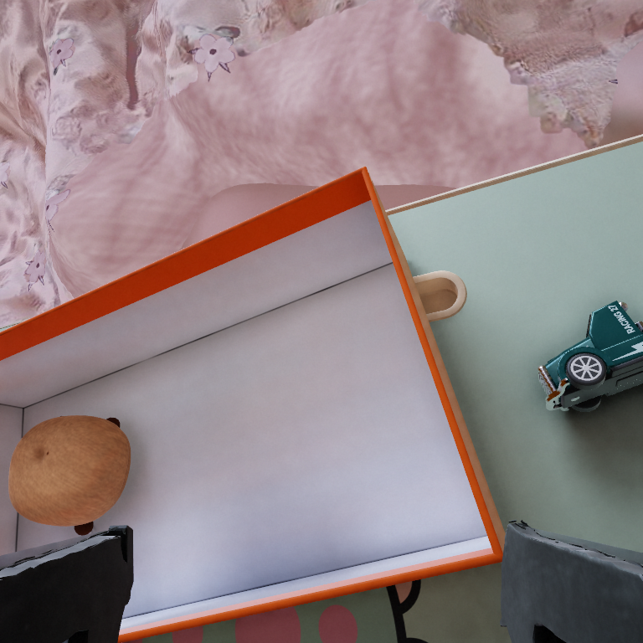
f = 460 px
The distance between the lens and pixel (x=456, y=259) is 21.4 centimetres.
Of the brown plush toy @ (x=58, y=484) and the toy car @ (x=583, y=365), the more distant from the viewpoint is the brown plush toy.
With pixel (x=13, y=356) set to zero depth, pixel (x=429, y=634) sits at -5.4 centimetres.
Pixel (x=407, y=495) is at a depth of 18.6 centimetres.
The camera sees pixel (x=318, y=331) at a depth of 22.5 centimetres.
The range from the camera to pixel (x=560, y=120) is 40.7 centimetres.
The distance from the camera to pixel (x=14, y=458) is 22.5 centimetres.
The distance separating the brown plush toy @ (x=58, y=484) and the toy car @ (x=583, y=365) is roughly 22.3 centimetres.
